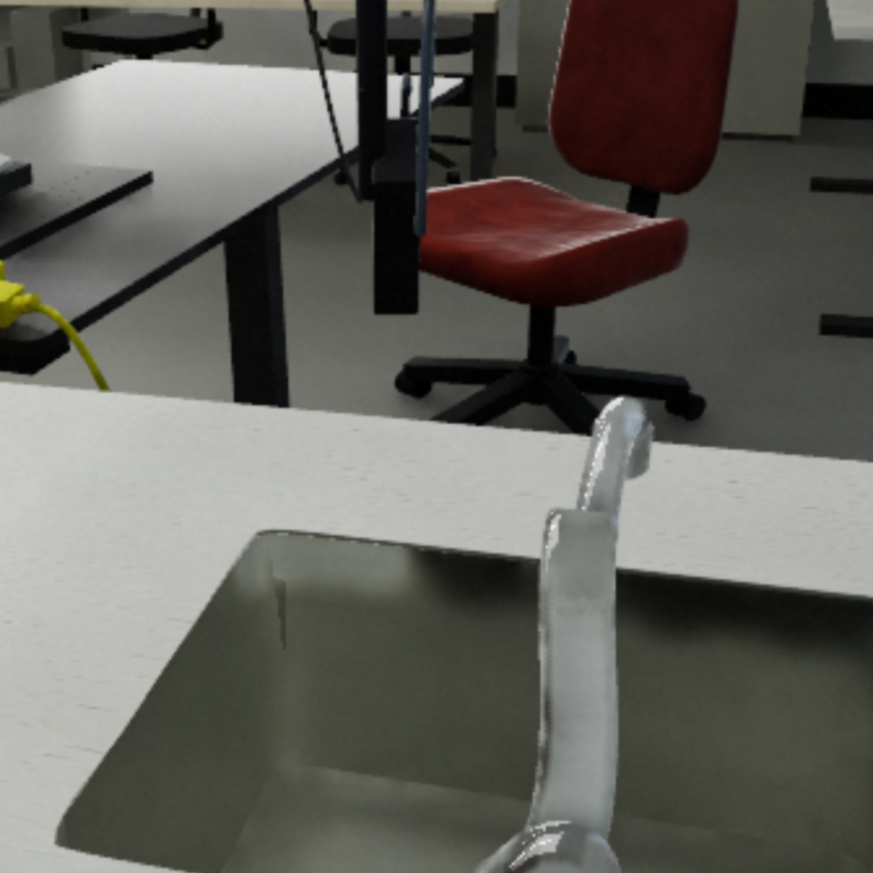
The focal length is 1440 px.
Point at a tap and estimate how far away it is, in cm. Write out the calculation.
Pixel: (588, 746)
Edge pixels: (540, 672), (615, 675)
Apparent size = √((615 - 540)² + (675 - 672)²) = 75 px
Actual size ≈ 2.1 cm
Depth = focal length × actual size / apparent size = 1440 × 2.1 / 75 = 40.3 cm
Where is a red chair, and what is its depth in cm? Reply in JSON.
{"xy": [596, 248], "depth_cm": 253.8}
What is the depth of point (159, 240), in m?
1.491
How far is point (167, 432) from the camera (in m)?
0.875
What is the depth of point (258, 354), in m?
2.399
